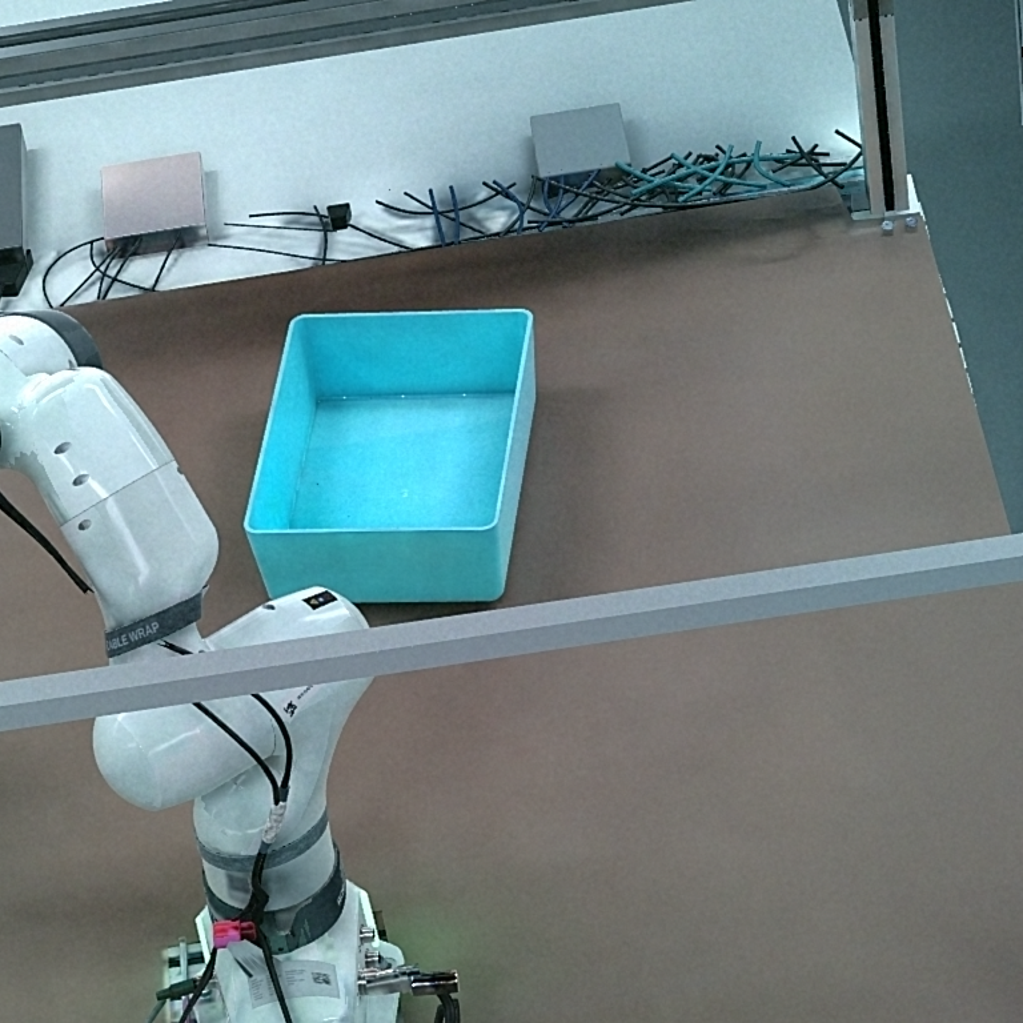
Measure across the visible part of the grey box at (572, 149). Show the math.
Actual size ≈ 9.7 cm
Endpoints: (535, 155), (627, 141)
Size in pixels = √((627 - 535)² + (155 - 141)²) = 93 px
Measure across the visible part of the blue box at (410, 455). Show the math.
Actual size ≈ 25.4 cm
Endpoints: (259, 455), (525, 455)
Size in pixels = 525 - 259 = 266 px
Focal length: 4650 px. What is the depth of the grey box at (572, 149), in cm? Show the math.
Depth = focal length · actual size / size in pixels = 4650 · 9.7 / 93 = 485.0 cm
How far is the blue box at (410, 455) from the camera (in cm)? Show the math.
Depth = focal length · actual size / size in pixels = 4650 · 25.4 / 266 = 444.0 cm
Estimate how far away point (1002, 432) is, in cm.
557.7
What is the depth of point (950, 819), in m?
4.07
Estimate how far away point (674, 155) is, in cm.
481.7
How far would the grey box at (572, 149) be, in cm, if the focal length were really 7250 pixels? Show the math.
Depth = focal length · actual size / size in pixels = 7250 · 9.7 / 93 = 756.2 cm
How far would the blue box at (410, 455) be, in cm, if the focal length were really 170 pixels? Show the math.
Depth = focal length · actual size / size in pixels = 170 · 25.4 / 266 = 16.2 cm
